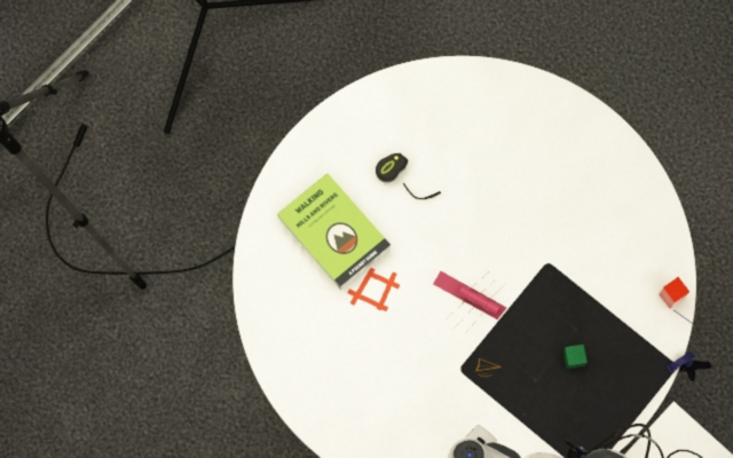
At what distance from the camera does the tripod at (5, 105) appear in meters?
=> 4.56 m
Find out if the magenta rolled strip at (493, 306) is farther than 7 m from the camera
Return a boolean.
=> False
Find the depth of the blue clamp at (687, 368). [meters]
=> 4.42 m
The black mat at (576, 317) is how far from the camera in meters?
=> 4.40 m
